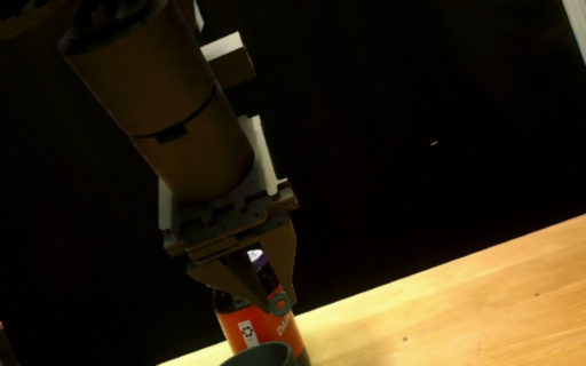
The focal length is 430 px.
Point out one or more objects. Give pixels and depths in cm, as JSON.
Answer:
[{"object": "washer", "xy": [272, 310], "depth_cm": 30.2}]

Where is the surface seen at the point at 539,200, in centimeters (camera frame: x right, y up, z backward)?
(46.6, -3.4, -80.7)

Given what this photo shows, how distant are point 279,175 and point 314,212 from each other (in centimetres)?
10.4

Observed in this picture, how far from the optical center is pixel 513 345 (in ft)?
1.168

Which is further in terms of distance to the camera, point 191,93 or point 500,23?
point 500,23

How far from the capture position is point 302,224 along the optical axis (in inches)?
35.10

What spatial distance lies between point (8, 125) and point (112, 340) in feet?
1.558

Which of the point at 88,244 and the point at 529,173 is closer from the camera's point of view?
the point at 529,173

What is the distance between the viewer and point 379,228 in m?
0.842

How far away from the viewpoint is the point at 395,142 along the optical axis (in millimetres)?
811

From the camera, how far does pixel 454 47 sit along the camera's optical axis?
2.608 ft

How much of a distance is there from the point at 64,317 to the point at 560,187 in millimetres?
1007

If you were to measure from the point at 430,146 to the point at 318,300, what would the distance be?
1.174 feet

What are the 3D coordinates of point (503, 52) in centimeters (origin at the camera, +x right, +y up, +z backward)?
(37.7, 23.5, -76.7)

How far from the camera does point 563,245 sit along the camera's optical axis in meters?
0.491

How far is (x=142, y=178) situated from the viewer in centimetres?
83.2

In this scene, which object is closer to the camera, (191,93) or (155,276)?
(191,93)

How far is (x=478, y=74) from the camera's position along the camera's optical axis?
0.793 metres
